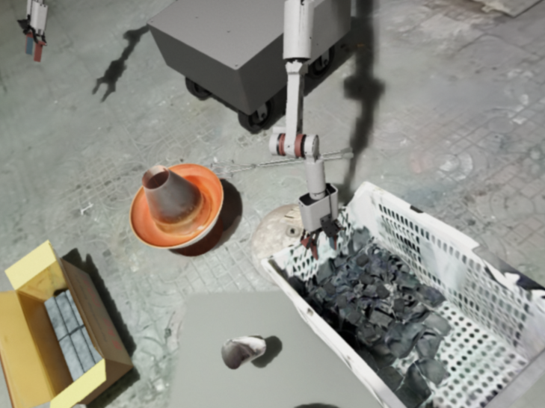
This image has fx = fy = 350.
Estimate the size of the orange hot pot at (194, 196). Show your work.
True size: about 31.0 cm
Opposite edges: (176, 165), (176, 251)
Apparent size = 251 - 165 = 86 px
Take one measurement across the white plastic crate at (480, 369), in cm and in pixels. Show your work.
True size: about 36.0 cm
Opposite edges: (350, 369), (478, 242)
Apparent size = sqrt((478 - 350)^2 + (369 - 242)^2) = 180 px
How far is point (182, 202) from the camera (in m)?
1.046
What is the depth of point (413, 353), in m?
0.865
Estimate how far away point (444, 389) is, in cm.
79.8
